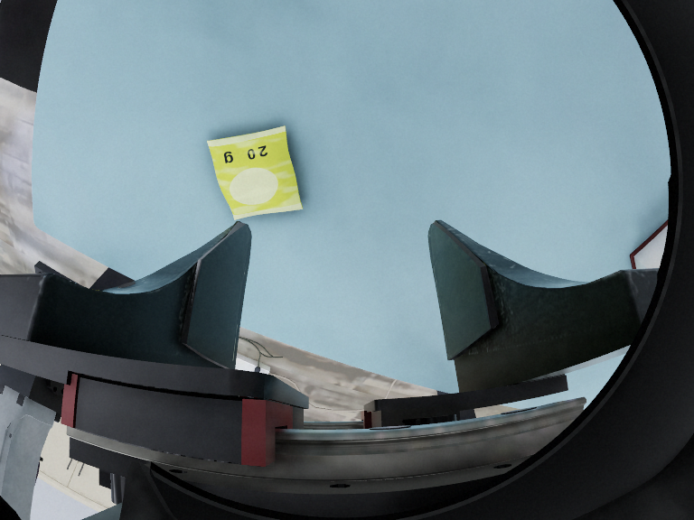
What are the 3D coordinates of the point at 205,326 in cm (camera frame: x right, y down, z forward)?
(-4.7, 2.2, 10.0)

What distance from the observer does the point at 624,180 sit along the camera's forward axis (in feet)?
0.797

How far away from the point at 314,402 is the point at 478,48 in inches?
69.94

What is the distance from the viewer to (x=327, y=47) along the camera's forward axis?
20.2 centimetres

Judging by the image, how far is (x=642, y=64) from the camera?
0.585 feet

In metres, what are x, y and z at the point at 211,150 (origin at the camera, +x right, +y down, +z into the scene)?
(-0.106, -0.086, 0.231)

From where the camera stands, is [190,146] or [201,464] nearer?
[201,464]

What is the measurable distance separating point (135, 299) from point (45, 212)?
0.370 m

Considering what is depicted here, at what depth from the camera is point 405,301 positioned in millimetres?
321

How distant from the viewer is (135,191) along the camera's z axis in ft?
0.850

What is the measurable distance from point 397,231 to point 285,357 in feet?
4.394

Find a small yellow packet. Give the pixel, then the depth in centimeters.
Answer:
(254,180), 23.6 centimeters

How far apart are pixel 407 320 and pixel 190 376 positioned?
31.7 cm

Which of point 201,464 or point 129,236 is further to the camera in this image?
point 129,236

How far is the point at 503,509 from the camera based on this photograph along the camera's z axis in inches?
0.49

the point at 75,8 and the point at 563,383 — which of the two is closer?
the point at 563,383

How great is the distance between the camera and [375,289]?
31.4cm

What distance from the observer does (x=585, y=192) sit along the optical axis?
0.833 feet
